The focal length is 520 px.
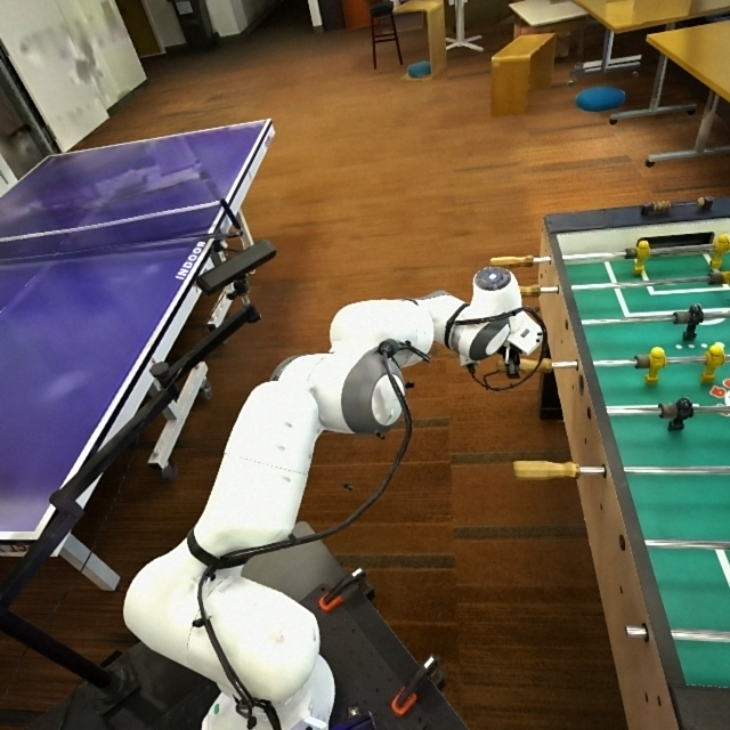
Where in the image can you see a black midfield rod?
(682,406)

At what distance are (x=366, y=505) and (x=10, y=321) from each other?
188.2 centimetres

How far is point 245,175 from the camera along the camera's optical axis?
2.633 metres

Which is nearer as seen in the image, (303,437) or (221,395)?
(303,437)

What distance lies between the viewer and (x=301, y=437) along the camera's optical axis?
2.094 ft

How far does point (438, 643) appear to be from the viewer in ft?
5.239

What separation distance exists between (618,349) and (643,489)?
42.1 cm

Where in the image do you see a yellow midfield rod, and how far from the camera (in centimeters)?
(653, 358), 118.0 centimeters

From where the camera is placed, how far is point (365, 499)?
2010mm

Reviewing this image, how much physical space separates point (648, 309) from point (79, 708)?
1595 mm

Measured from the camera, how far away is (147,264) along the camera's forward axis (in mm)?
2071

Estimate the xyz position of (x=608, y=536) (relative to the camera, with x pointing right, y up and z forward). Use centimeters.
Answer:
(47.4, -33.4, 100.6)

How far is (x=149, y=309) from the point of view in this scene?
1.823m

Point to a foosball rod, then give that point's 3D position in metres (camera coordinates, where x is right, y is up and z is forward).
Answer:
(575, 472), at (0.411, -0.211, 1.010)

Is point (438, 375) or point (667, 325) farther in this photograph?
point (438, 375)

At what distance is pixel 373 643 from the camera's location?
0.936 meters

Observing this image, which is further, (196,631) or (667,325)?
(667,325)

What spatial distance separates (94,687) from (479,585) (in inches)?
45.78

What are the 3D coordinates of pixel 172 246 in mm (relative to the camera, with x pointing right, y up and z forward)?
(-797, 489, 2141)

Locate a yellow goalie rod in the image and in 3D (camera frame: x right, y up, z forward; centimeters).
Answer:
[643, 253], at (79.8, 31.8, 147.9)

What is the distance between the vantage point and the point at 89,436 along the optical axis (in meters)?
1.413
